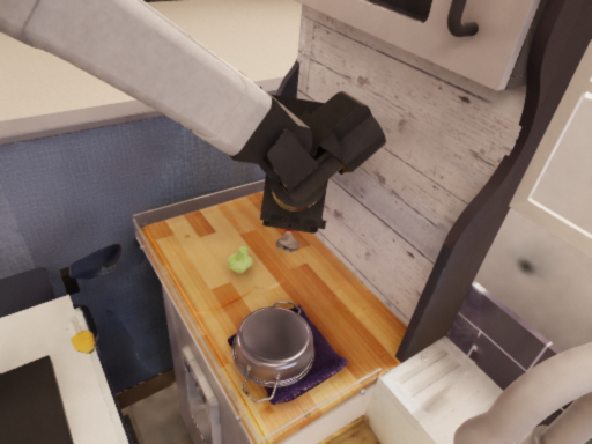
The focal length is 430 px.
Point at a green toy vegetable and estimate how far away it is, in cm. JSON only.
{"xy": [236, 264], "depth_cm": 61.6}
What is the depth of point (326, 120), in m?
0.407
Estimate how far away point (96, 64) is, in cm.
25.9
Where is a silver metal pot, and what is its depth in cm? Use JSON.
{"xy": [272, 339], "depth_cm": 48.8}
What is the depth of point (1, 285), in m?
0.581
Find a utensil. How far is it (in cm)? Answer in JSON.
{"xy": [288, 237], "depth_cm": 60.0}
